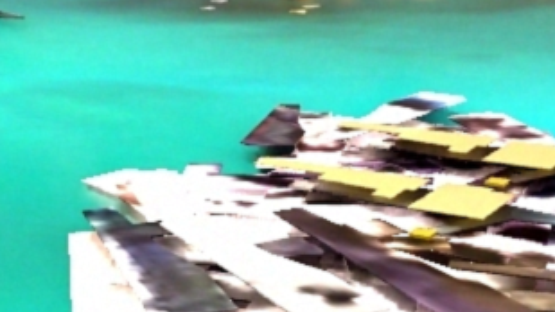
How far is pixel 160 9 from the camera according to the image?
42.0 centimetres

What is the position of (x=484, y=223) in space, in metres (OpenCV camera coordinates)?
(0.029, 0.010, 0.188)

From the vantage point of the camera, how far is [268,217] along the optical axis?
0.667 ft

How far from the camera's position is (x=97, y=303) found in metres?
0.167

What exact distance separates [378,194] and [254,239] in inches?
0.95

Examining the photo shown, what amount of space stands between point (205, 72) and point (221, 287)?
155 mm

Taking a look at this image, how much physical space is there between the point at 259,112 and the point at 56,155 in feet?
0.169

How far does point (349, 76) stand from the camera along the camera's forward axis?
1.025 ft

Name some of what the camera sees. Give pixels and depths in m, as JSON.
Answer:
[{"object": "dark purple strip", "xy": [455, 305], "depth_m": 0.156}]

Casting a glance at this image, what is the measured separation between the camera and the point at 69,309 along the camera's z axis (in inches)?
6.62

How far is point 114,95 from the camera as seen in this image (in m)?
0.294

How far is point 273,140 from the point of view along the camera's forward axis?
0.236 metres

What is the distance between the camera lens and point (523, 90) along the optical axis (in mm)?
294

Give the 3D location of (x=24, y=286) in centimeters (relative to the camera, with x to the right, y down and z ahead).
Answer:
(-3.5, 1.8, 17.6)
